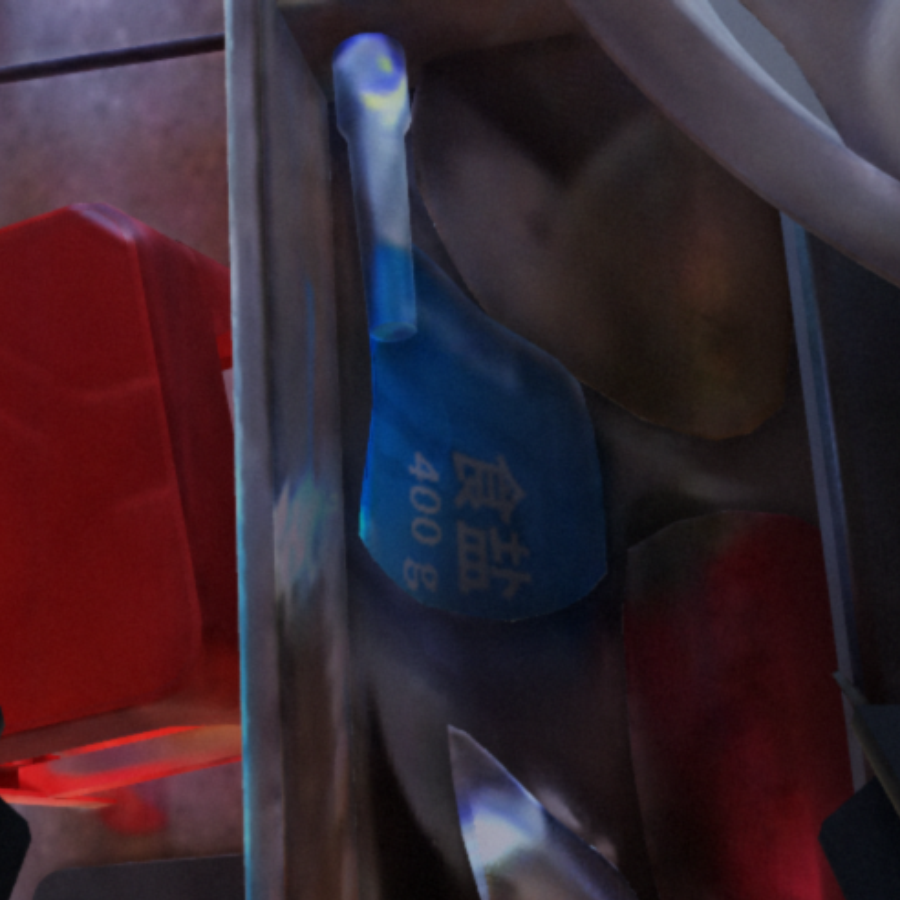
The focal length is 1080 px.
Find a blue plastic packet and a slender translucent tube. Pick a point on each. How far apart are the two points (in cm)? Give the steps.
Blue plastic packet: pixel (449, 522), depth ≈ 36.4 cm
Slender translucent tube: pixel (383, 244), depth ≈ 35.8 cm
Difference across the image ≈ 9.5 cm
Depth difference = 36.4 − 35.8 = 0.6 cm
Straight-line distance = √(difference across the image² + depth difference²) = √(9.5² + 0.6²) = 9.5 cm
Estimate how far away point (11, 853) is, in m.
0.120
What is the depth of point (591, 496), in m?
0.379
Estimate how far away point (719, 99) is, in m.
0.178
